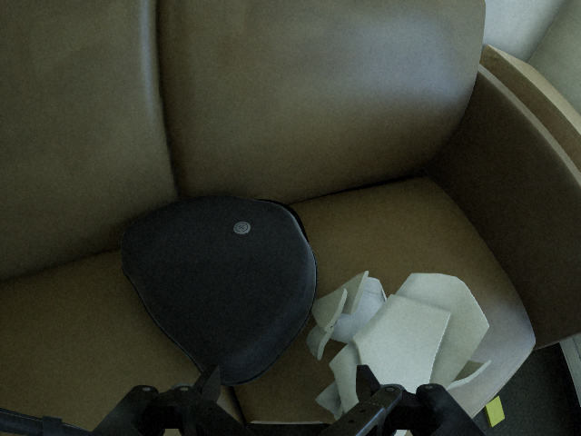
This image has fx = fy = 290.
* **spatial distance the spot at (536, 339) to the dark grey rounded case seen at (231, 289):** 0.663 metres
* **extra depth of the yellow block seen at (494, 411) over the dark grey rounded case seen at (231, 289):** 0.395 metres
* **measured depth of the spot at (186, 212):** 0.373 metres
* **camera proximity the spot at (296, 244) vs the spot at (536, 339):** The spot at (296, 244)
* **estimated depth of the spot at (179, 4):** 0.219 metres
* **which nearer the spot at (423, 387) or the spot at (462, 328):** The spot at (423, 387)
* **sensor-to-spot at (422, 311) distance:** 0.246 metres
